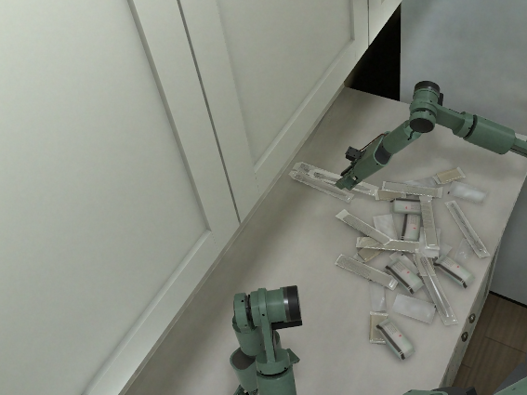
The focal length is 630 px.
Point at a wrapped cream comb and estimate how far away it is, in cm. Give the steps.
Pixel: (395, 244)
Edges: (356, 241), (419, 247)
Apparent size = √((419 − 356)² + (247 − 241)²) = 63 px
Physical size ≈ 15.1 cm
Distance from the camera = focal length × physical size / apparent size = 630 × 15.1 / 63 = 151.0 cm
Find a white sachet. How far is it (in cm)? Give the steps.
Pixel: (421, 307)
Edges: (395, 301), (433, 314)
Apparent size = √((433 − 395)² + (314 − 301)²) = 40 px
Physical size ≈ 9.2 cm
Distance from the camera = focal length × physical size / apparent size = 630 × 9.2 / 40 = 144.9 cm
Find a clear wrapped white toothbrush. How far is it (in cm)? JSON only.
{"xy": [315, 173], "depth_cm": 165.0}
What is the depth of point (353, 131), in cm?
183.8
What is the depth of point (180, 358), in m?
1.42
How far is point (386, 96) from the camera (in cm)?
243.5
